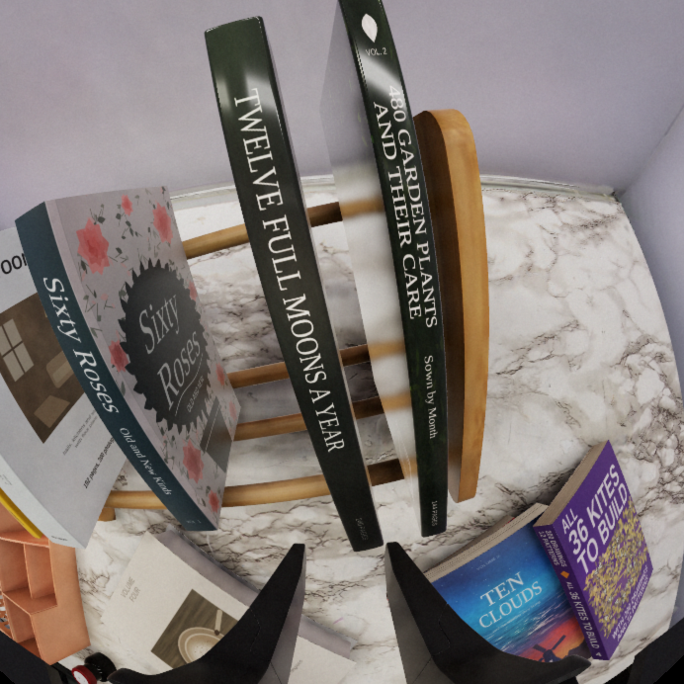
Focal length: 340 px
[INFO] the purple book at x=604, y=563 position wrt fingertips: 23.2 cm to the right, 14.2 cm down, 3.6 cm forward
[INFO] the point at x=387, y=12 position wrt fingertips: 4.5 cm to the right, 32.7 cm up, 18.8 cm forward
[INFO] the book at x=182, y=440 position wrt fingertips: 8.9 cm to the left, 0.1 cm up, 6.8 cm forward
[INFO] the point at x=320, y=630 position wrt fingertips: 1.7 cm to the left, 22.7 cm down, 6.8 cm forward
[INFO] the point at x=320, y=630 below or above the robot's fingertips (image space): below
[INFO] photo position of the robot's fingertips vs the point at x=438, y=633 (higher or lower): higher
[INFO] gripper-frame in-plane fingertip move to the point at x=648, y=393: 36.8 cm to the right, 4.2 cm down
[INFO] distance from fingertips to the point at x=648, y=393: 40.4 cm
